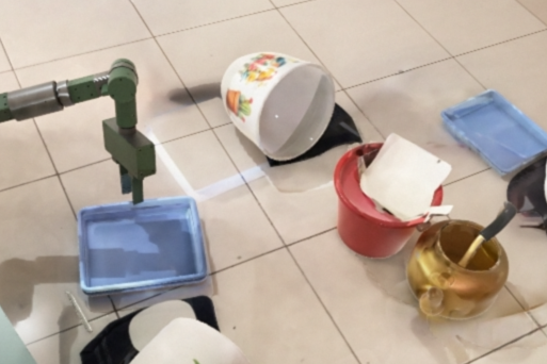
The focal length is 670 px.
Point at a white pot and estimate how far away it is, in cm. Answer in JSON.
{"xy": [280, 115], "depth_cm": 177.4}
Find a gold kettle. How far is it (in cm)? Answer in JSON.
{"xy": [454, 269], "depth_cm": 135.7}
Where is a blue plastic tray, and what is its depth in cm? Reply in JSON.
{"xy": [497, 138], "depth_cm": 181.9}
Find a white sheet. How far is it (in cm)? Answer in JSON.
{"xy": [395, 184], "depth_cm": 144.6}
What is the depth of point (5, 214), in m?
1.523
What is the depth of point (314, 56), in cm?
198.3
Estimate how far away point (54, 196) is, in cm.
156.8
